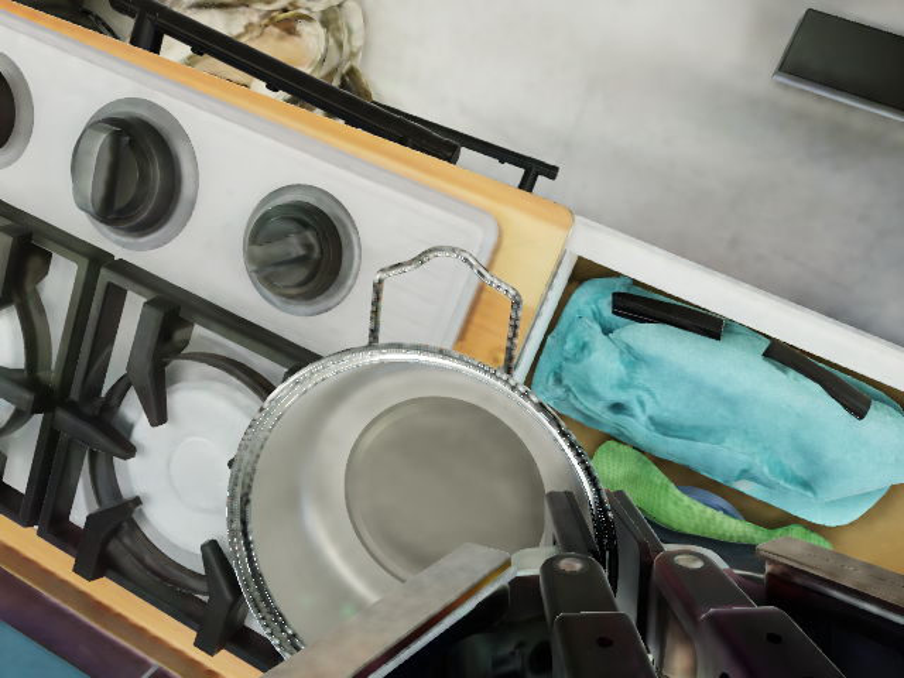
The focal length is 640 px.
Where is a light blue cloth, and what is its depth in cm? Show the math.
Location: (653, 349)
Edge pixels: (698, 472), (758, 333)
Apparent size = √((758 - 698)² + (472 - 333)²) = 151 px
True size ≈ 7.0 cm
Distance from the camera = focal length · true size / apparent size = 640 · 7.0 / 151 = 29.7 cm
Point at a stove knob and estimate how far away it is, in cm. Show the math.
Location: (139, 191)
Edge pixels: (123, 115), (123, 231)
Apparent size = 231 - 115 = 116 px
True size ≈ 4.4 cm
Distance from the camera = focal length · true size / apparent size = 640 · 4.4 / 116 = 24.3 cm
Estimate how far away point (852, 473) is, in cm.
27.0
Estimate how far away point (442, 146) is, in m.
0.298
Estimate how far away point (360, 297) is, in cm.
24.3
